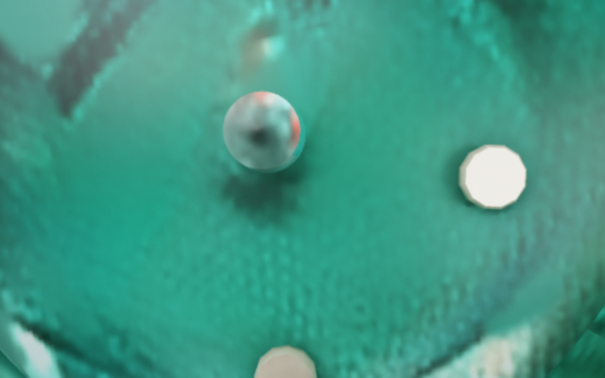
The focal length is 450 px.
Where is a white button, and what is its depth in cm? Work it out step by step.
Location: (477, 180)
Edge pixels: (458, 176), (526, 176)
Size in the image = 526 - 458 = 68 px
True size ~ 1.6 cm
Depth = focal length * true size / size in the image = 450 * 1.6 / 68 = 10.6 cm
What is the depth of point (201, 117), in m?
0.12
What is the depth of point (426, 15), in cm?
11.4
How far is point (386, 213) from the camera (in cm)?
11.7
